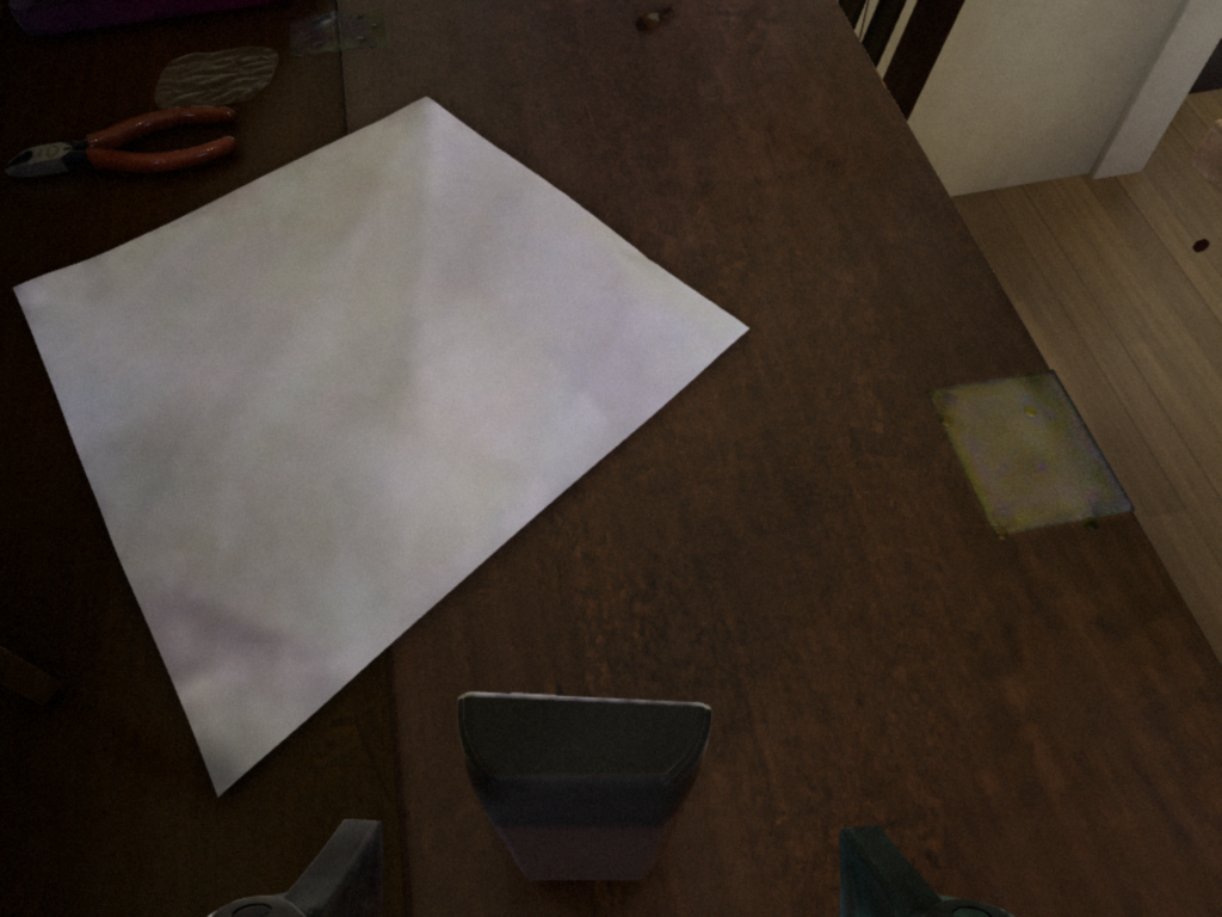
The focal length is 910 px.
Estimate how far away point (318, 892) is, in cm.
13.9
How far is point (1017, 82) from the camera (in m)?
1.434
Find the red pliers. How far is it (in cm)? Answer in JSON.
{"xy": [82, 153], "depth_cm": 51.6}
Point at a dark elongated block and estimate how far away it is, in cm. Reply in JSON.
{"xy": [547, 776], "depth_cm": 18.8}
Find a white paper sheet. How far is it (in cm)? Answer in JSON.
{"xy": [271, 411], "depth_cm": 42.9}
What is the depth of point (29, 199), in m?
0.513
